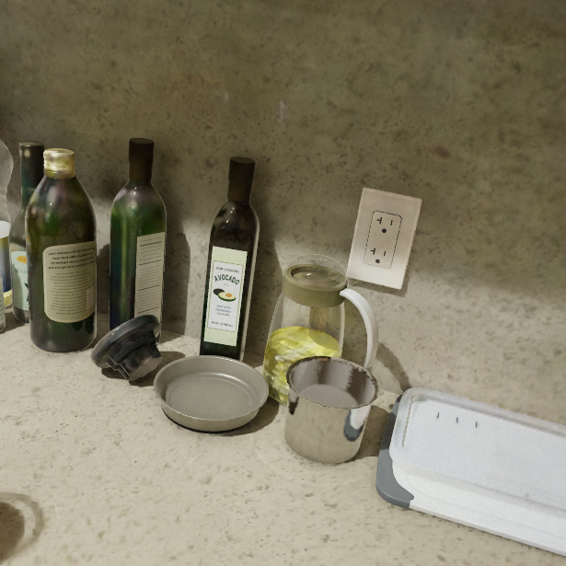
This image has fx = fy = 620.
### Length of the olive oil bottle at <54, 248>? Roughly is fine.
about 9 in

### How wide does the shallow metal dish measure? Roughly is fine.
about 5 in

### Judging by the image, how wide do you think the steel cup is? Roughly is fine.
about 4 in

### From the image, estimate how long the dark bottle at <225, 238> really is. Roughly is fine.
about 8 in

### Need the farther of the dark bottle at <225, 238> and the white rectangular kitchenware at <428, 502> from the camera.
the dark bottle

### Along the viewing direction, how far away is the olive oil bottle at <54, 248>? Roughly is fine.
about 29 in

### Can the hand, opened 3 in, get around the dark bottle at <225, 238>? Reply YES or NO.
YES

